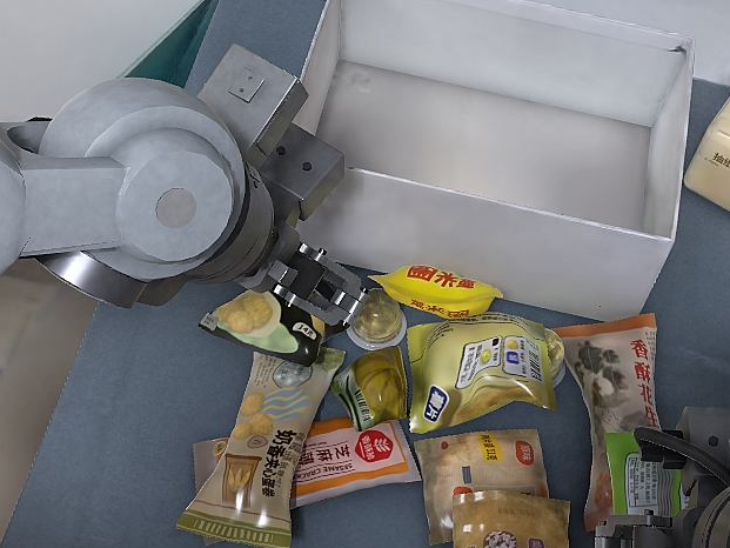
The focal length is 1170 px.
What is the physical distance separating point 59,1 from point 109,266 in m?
0.711

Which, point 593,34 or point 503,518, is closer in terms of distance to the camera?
point 503,518

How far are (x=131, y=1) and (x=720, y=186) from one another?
59.1 centimetres

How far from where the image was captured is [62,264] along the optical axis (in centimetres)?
54.3

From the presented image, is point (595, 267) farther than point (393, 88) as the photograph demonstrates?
No

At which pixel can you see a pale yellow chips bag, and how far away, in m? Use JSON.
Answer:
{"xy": [464, 366], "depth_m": 0.833}

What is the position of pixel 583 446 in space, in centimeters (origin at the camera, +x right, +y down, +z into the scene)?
(16.2, 12.8, 85.7)

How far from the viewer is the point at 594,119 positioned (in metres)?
1.025

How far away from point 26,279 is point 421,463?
35.44 inches

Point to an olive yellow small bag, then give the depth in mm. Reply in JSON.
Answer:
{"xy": [380, 375], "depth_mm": 839}

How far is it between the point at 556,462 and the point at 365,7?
40.9cm

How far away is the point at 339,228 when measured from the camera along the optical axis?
35.14 inches

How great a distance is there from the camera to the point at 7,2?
1.198 metres

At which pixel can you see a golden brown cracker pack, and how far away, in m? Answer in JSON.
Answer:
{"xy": [497, 535], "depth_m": 0.789}

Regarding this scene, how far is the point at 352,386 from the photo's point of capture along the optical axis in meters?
0.849

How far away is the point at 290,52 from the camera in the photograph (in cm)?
105.0

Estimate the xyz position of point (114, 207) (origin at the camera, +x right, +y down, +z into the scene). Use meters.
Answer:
(-0.109, -0.029, 0.521)

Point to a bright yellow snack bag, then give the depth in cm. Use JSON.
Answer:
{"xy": [440, 295], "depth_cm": 82.9}

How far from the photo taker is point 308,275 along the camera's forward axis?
73.0cm

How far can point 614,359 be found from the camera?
2.812 ft

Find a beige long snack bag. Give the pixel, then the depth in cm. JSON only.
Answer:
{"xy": [258, 474], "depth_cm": 77.2}

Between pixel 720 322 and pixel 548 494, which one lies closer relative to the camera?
pixel 548 494
